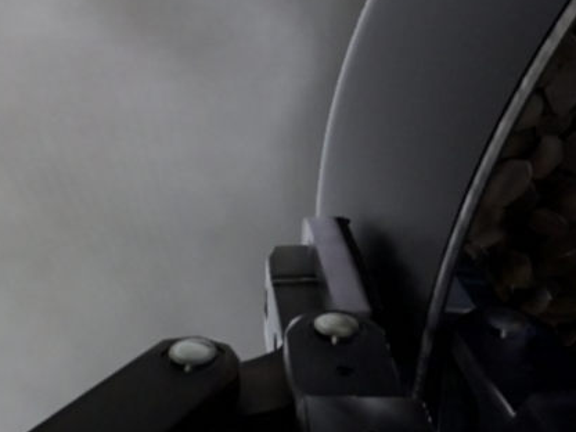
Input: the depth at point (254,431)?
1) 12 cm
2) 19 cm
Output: 1) 12 cm
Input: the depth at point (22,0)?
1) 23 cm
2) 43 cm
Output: 1) 23 cm
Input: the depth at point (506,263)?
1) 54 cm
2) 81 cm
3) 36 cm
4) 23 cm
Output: 4) 23 cm
